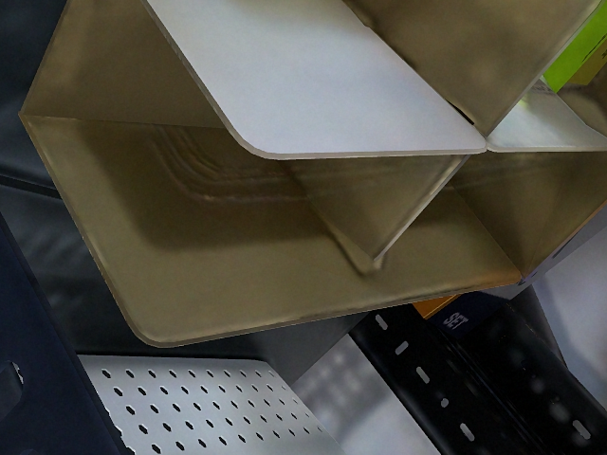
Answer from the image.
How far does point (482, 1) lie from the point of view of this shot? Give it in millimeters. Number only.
226
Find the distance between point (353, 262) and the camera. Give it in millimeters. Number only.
260
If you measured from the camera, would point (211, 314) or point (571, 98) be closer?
point (211, 314)
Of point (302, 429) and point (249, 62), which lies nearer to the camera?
point (249, 62)
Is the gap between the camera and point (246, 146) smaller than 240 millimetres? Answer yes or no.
yes
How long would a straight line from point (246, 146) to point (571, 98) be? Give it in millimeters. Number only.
164
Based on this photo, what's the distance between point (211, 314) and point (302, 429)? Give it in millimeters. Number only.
232
